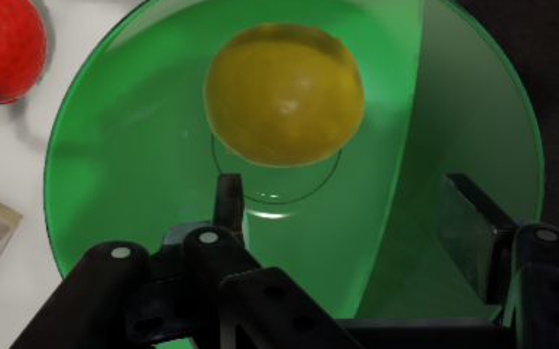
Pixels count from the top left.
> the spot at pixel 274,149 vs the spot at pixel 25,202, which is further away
The spot at pixel 25,202
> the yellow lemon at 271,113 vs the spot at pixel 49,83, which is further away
The spot at pixel 49,83
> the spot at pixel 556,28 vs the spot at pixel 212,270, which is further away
The spot at pixel 556,28
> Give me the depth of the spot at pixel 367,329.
3.8 inches
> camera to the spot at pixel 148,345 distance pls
4.6 inches
